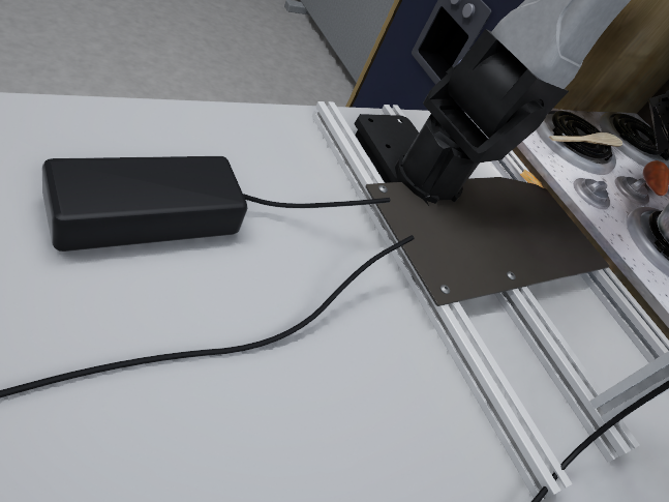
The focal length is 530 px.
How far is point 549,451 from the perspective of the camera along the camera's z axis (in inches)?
14.59

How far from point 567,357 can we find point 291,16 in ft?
6.24

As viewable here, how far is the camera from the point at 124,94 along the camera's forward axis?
1404mm

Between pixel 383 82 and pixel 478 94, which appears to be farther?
pixel 383 82

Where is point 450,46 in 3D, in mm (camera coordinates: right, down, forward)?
(193, -341, 879)

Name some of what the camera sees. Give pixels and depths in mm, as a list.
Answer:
- power supply [137, 184]: 369 mm
- orange vegetable [658, 176]: 753 mm
- light wooden spoon [601, 140]: 768 mm

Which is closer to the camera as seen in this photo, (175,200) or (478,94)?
(175,200)

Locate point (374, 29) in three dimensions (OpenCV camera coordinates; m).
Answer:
(0.129, -0.711, 1.698)

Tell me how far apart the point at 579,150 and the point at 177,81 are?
45.95 inches

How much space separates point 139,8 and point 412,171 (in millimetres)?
1537

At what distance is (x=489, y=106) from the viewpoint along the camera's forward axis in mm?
437

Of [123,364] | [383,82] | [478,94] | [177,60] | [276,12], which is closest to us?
[123,364]

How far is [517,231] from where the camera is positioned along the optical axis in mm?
521

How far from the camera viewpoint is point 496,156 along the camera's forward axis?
0.46 meters

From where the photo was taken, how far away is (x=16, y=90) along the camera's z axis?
4.180 feet

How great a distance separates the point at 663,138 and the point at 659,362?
0.50 metres

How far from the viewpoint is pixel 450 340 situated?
420 millimetres

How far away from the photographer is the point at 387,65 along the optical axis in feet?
3.11
